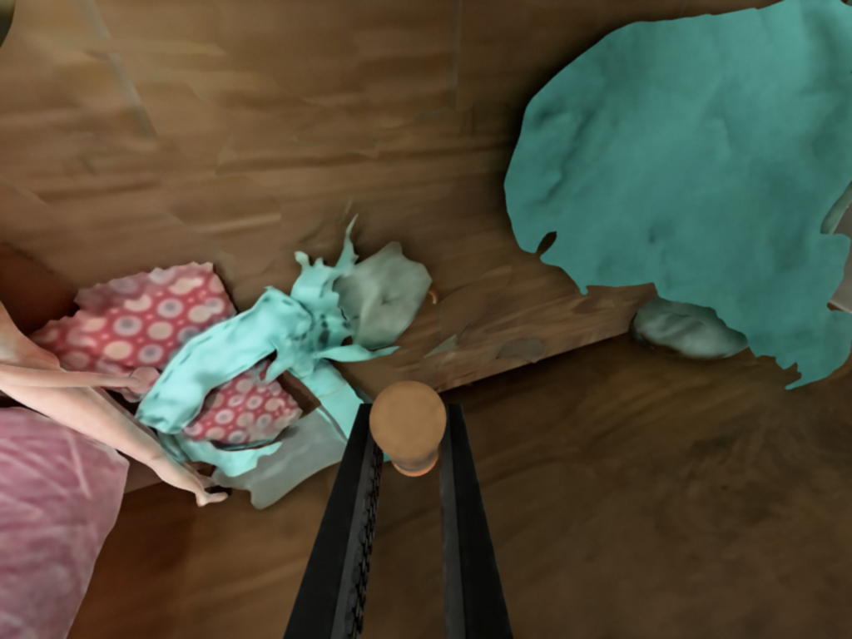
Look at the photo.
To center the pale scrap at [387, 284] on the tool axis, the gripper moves 0.6 inches to the left and 0.5 inches up.
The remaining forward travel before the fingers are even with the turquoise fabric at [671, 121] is 5.4 inches.
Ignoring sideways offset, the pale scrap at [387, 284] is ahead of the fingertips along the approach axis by 3.6 inches.
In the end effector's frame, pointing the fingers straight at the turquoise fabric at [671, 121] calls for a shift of 5.6 inches to the right and 3.6 inches up.
